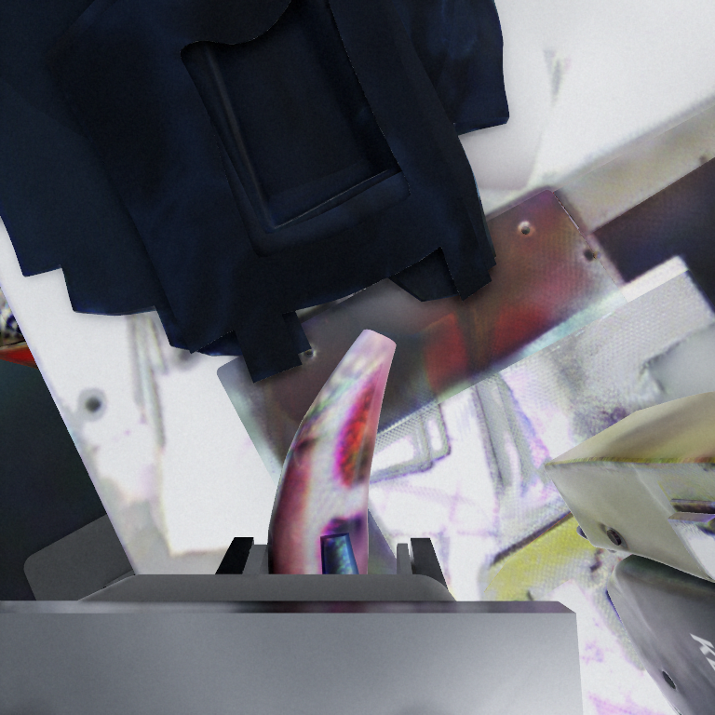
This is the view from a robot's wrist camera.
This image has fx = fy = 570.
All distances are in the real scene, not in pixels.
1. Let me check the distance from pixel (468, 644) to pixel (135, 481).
466 millimeters
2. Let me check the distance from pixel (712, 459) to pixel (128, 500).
401 millimeters
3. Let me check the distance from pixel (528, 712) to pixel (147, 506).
463 millimeters
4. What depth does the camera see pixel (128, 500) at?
441 millimeters
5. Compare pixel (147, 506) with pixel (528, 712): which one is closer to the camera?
Pixel (528, 712)
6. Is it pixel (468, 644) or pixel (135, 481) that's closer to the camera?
Pixel (468, 644)
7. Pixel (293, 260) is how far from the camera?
430 millimeters
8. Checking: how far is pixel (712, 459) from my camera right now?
168 millimeters
